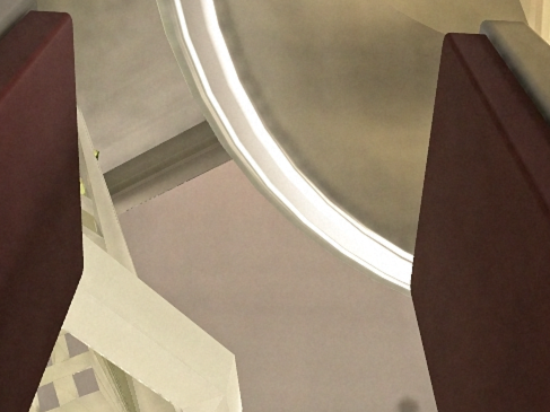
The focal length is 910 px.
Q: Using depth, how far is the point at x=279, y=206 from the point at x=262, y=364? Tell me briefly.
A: Around 34.9 cm.
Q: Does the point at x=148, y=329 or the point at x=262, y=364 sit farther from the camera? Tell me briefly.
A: The point at x=262, y=364 is farther.
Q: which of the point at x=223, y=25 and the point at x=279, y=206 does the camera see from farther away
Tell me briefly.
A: The point at x=279, y=206 is more distant.
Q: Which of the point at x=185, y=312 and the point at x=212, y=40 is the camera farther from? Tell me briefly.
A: The point at x=185, y=312 sits farther back.
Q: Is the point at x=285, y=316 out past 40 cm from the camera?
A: yes
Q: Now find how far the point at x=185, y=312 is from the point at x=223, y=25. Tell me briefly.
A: 40.6 cm
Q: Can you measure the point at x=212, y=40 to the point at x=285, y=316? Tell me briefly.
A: Roughly 38.7 cm.
